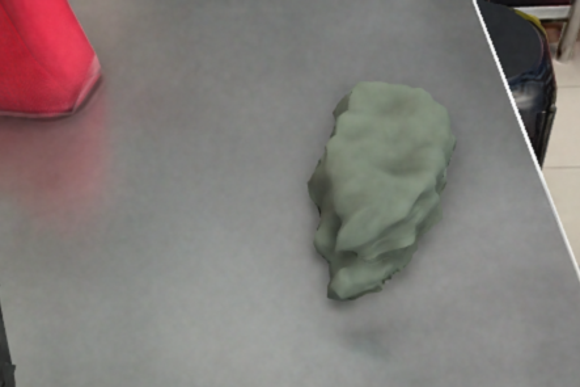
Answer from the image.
Only counting the approach direction, the surface at <356, 263> is forward of the fingertip plane by 0.273 m.
The surface at <325, 180> is located 0.319 m from the end effector's fingertips.
I need to move sideways to line up with the surface at <356, 263>, and the move is 0.006 m to the right.
